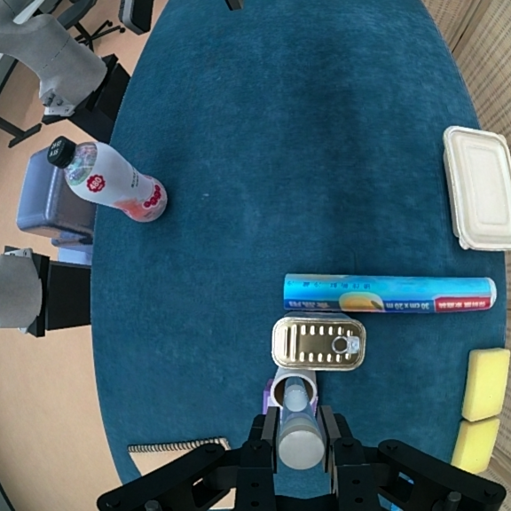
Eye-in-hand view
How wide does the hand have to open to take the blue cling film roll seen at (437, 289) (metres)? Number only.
0.044
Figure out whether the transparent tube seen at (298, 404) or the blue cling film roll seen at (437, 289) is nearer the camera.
transparent tube
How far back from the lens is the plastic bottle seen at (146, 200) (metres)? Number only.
0.324
